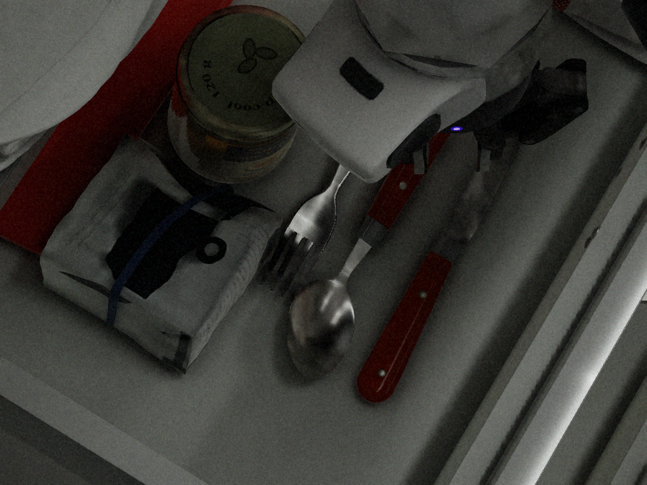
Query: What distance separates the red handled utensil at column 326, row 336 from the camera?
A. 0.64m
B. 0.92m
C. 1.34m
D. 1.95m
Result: C
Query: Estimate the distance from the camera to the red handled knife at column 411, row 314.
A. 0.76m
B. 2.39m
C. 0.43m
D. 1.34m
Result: D
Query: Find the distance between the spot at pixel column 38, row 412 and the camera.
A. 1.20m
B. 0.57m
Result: A
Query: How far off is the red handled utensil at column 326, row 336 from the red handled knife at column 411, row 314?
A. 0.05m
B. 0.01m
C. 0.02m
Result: A
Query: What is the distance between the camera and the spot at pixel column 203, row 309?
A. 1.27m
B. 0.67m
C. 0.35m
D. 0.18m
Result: A
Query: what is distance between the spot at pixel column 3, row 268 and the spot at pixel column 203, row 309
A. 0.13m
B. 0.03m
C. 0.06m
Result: A
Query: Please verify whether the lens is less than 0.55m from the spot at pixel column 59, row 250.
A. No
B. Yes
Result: A
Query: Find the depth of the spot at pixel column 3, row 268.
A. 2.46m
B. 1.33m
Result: B
